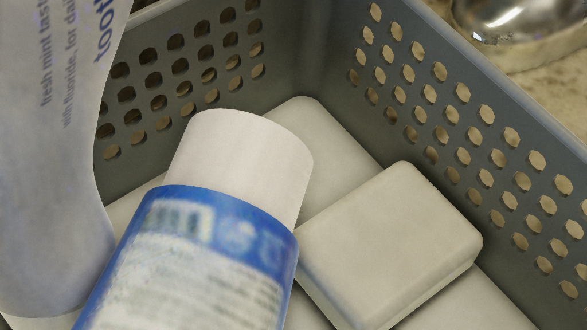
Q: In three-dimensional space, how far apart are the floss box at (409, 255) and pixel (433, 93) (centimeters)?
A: 7.5
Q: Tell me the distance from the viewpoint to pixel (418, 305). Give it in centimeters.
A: 20.9
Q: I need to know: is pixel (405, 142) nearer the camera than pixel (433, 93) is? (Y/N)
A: Y
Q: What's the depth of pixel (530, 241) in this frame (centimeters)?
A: 20.0
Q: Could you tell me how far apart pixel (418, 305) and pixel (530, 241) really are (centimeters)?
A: 3.4
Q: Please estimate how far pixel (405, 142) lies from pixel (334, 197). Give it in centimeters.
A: 2.7
